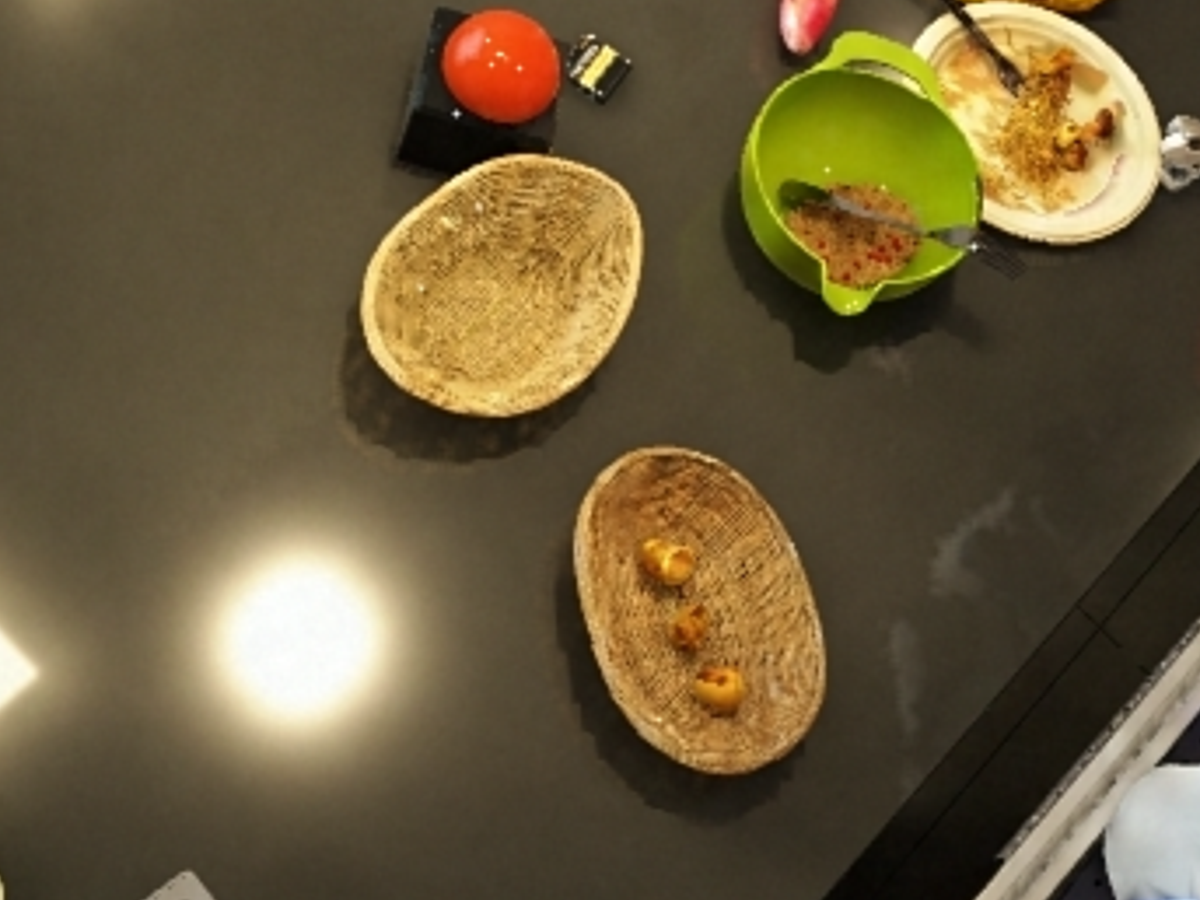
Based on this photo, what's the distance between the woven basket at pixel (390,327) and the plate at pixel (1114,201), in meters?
It's about 0.64 m.
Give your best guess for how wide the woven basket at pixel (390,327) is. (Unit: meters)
I'd estimate 0.17 m.
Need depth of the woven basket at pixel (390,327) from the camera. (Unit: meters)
1.28 m or so.
